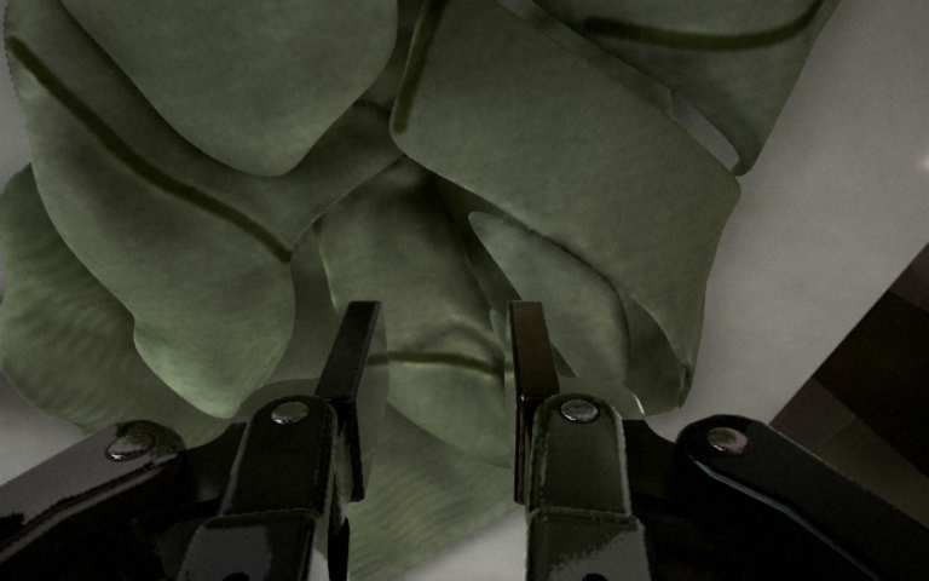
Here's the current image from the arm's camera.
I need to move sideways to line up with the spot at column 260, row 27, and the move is 0.04m to the left.
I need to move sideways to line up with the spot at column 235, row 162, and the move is 0.05m to the left.
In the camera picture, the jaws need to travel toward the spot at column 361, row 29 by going up.
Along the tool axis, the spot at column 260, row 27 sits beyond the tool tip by 0.01m.
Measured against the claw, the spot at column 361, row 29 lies left.
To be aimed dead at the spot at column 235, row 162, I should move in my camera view up.
